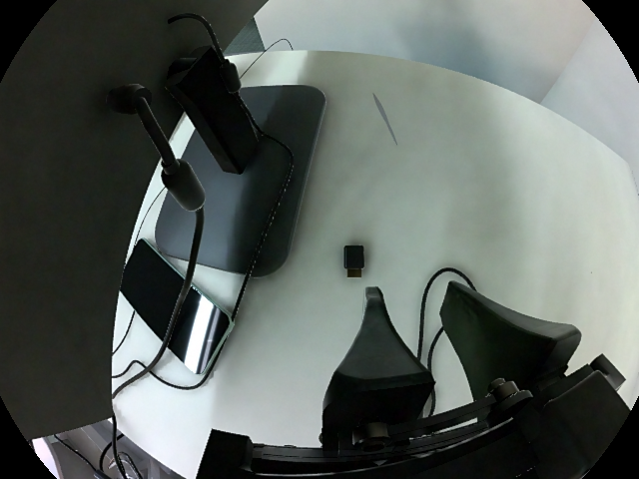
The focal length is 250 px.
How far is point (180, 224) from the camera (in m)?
0.221
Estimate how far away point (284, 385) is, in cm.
18.4
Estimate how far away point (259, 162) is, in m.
0.226
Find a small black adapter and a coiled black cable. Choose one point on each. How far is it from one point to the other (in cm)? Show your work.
Small black adapter: pixel (356, 251), depth ≈ 19.7 cm
Coiled black cable: pixel (468, 281), depth ≈ 18.4 cm
Gap in the image plane ≈ 10.3 cm
Depth gap = 19.7 - 18.4 = 1.3 cm
Straight-line distance = √(gap in the image plane² + depth gap²) = √(10.3² + 1.3²) = 10.4 cm
